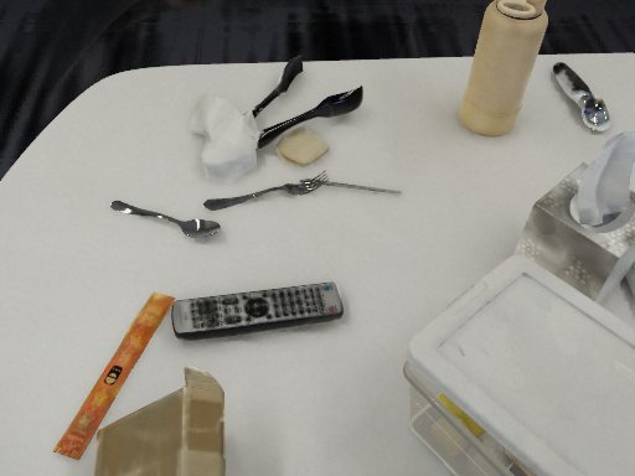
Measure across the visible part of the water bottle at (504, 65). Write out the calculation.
Actual size ≈ 8.8 cm
Edge pixels: (473, 57), (531, 72)
Apparent size = √((531 − 473)² + (72 − 57)²) = 60 px
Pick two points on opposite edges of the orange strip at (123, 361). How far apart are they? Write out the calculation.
Actual size ≈ 21.6 cm
Edge pixels: (65, 456), (165, 295)
Apparent size = √((165 − 65)² + (456 − 295)²) = 190 px
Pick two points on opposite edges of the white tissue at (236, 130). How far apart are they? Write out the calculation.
Actual size ≈ 8.1 cm
Edge pixels: (206, 141), (256, 124)
Apparent size = √((256 − 206)² + (141 − 124)²) = 53 px
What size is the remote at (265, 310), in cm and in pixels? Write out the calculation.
Actual size ≈ 20.4 cm
Edge pixels: (172, 322), (342, 301)
Apparent size = √((342 − 172)² + (322 − 301)²) = 171 px
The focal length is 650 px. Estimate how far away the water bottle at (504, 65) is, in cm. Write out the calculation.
Distance from the camera = focal length × actual size ÷ apparent size = 650 × 8.8 ÷ 60 = 95.3 cm
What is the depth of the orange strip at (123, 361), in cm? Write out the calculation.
Distance from the camera = focal length × actual size ÷ apparent size = 650 × 21.6 ÷ 190 = 73.9 cm
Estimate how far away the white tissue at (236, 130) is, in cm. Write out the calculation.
Distance from the camera = focal length × actual size ÷ apparent size = 650 × 8.1 ÷ 53 = 99.3 cm
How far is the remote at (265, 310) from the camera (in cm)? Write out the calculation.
Distance from the camera = focal length × actual size ÷ apparent size = 650 × 20.4 ÷ 171 = 77.5 cm
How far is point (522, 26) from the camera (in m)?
0.891
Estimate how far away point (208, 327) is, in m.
0.756
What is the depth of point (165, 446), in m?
0.574
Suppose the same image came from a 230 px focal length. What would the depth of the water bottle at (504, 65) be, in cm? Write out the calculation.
Distance from the camera = focal length × actual size ÷ apparent size = 230 × 8.8 ÷ 60 = 33.7 cm
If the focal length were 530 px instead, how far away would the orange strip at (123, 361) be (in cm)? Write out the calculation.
Distance from the camera = focal length × actual size ÷ apparent size = 530 × 21.6 ÷ 190 = 60.3 cm
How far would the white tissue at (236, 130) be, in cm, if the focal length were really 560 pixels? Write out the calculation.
Distance from the camera = focal length × actual size ÷ apparent size = 560 × 8.1 ÷ 53 = 85.6 cm
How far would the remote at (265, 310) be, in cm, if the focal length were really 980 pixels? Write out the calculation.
Distance from the camera = focal length × actual size ÷ apparent size = 980 × 20.4 ÷ 171 = 116.9 cm
